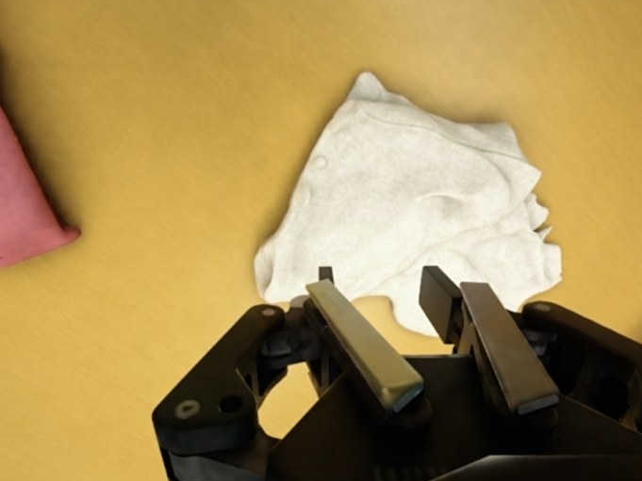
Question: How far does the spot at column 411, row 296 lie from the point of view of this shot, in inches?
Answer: 12.0 in

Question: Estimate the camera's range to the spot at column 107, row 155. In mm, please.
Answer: 275 mm

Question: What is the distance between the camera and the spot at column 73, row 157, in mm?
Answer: 274 mm

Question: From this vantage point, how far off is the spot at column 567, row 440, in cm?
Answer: 6.7 cm

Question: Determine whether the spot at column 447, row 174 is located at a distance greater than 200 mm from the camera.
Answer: yep

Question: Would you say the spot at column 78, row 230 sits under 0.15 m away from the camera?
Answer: nope

